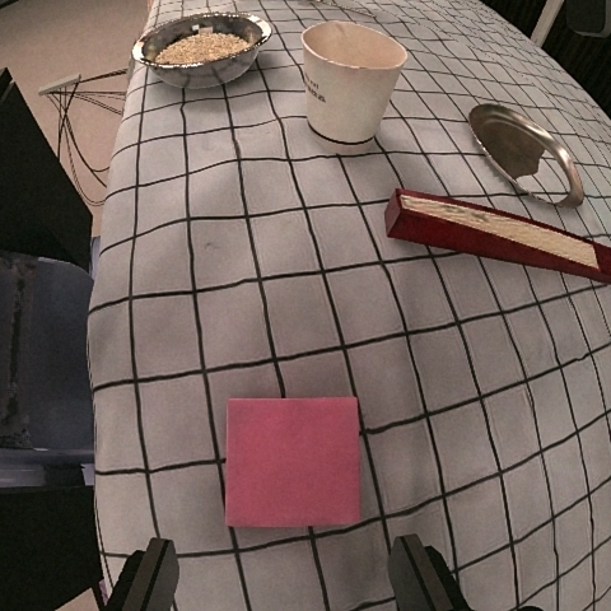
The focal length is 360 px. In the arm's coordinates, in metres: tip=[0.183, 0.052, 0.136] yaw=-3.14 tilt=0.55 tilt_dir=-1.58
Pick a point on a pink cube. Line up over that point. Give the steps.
Pink cube: at (279, 471)
Going straight down, the gripper lands at: (280, 525)
Gap right in the image ≈ -0.002 m
Gap up in the image ≈ 0.031 m
Image right, in the arm's axes = (cos(yaw), sin(yaw)) = (cos(-3.14), sin(-3.14)) = (-1.000, -0.002)
Image up, in the arm's axes = (-sin(yaw), cos(yaw)) = (0.002, -1.000)
Move = gap right × image right + gap up × image up = -0.002 × (-1.000, -0.002) + 0.031 × (0.002, -1.000) = (0.002, -0.031) m
Target = tip + move = (0.183, 0.052) + (0.002, -0.031) = (0.185, 0.021) m
Length of the move = √(0.002² + (-0.031)²) = 0.031 m
Lined up before the move (within 0.02 m)? 0.031 ≥ 0.02, so no
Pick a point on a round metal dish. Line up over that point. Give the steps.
Round metal dish: at (519, 150)
Going straight down, the gripper lands at: (280, 525)
Gap right in the image ≈ 0.237 m
Gap up in the image ≈ 0.285 m
Image right, in the arm's axes = (cos(yaw), sin(yaw)) = (cos(-3.14), sin(-3.14)) = (-1.000, -0.002)
Image up, in the arm's axes = (-sin(yaw), cos(yaw)) = (0.002, -1.000)
Move = gap right × image right + gap up × image up = 0.237 × (-1.000, -0.002) + 0.285 × (0.002, -1.000) = (-0.236, -0.285) m
Target = tip + move = (0.183, 0.052) + (-0.236, -0.285) = (-0.053, -0.233) m
Length of the move = √((-0.236)² + (-0.285)²) = 0.370 m
Lined up before the move (within 0.02 m)? 0.370 ≥ 0.02, so no
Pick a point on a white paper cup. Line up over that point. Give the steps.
White paper cup: at (371, 69)
Going straight down, the gripper lands at: (280, 525)
Gap right in the image ≈ 0.052 m
Gap up in the image ≈ 0.232 m
Image right, in the arm's axes = (cos(yaw), sin(yaw)) = (cos(-3.14), sin(-3.14)) = (-1.000, -0.002)
Image up, in the arm's axes = (-sin(yaw), cos(yaw)) = (0.002, -1.000)
Move = gap right × image right + gap up × image up = 0.052 × (-1.000, -0.002) + 0.232 × (0.002, -1.000) = (-0.052, -0.232) m
Target = tip + move = (0.183, 0.052) + (-0.052, -0.232) = (0.131, -0.180) m
Length of the move = √((-0.052)² + (-0.232)²) = 0.238 m
Lined up before the move (within 0.02 m)? 0.238 ≥ 0.02, so no
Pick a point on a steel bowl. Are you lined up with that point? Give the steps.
Steel bowl: at (245, 24)
Going straight down, the gripper lands at: (280, 525)
Gap right in the image ≈ -0.033 m
Gap up in the image ≈ 0.419 m
Image right, in the arm's axes = (cos(yaw), sin(yaw)) = (cos(-3.14), sin(-3.14)) = (-1.000, -0.002)
Image up, in the arm's axes = (-sin(yaw), cos(yaw)) = (0.002, -1.000)
Move = gap right × image right + gap up × image up = -0.033 × (-1.000, -0.002) + 0.419 × (0.002, -1.000) = (0.034, -0.419) m
Target = tip + move = (0.183, 0.052) + (0.034, -0.419) = (0.217, -0.367) m
Length of the move = √(0.034² + (-0.419)²) = 0.420 m
Lined up (within 0.02 m)? 0.420 ≥ 0.02, so no
